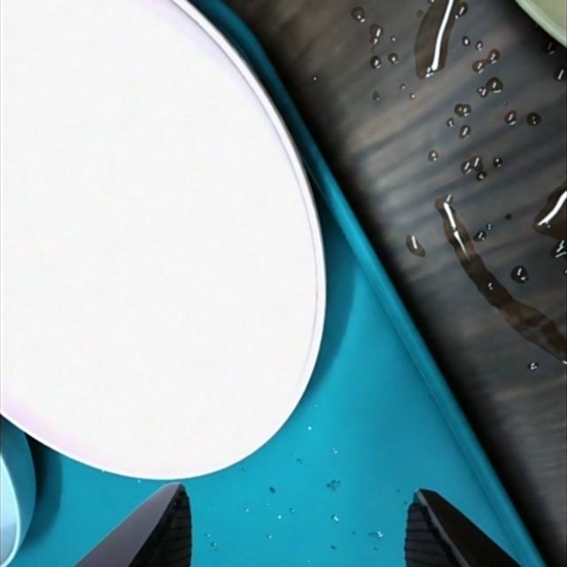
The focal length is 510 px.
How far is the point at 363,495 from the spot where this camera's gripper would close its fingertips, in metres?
0.103

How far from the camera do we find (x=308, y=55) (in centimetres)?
15.4

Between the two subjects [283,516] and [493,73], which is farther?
[283,516]

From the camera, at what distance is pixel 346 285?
16.6 centimetres

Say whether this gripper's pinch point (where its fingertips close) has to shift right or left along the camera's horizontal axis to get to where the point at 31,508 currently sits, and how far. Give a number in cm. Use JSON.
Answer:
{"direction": "left", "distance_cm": 12.8}

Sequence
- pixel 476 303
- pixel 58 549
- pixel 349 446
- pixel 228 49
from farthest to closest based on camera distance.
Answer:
1. pixel 58 549
2. pixel 349 446
3. pixel 476 303
4. pixel 228 49

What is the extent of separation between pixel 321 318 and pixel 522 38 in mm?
89

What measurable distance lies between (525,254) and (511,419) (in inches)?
2.06

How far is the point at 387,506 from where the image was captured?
183mm

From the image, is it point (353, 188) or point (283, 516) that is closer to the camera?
point (353, 188)

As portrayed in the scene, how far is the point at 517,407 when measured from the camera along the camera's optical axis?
0.157 meters

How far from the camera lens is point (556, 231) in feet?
0.455

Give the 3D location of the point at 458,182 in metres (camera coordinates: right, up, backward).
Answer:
(0.050, 0.029, -0.146)

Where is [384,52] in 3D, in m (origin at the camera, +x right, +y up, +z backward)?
(0.029, 0.065, -0.145)

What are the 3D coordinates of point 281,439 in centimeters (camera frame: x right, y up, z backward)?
(-0.1, -6.0, -19.5)

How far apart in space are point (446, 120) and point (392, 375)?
80 mm

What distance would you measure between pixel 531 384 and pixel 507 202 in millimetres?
55

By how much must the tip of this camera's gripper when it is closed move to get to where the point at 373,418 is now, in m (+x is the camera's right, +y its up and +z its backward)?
(0.028, -0.004, -0.083)

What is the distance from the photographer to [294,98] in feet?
0.523

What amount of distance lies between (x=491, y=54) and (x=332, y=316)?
0.089m

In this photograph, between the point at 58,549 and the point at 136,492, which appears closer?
the point at 136,492

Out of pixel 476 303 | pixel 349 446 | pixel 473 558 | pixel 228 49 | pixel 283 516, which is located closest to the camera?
pixel 473 558

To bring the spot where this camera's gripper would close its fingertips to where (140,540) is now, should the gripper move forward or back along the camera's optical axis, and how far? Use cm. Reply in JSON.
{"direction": "back", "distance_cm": 2.4}

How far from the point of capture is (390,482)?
7.07 inches

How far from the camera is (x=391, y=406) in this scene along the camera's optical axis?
171 mm

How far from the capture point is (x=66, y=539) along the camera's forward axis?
275 millimetres

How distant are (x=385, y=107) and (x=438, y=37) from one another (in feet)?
0.073
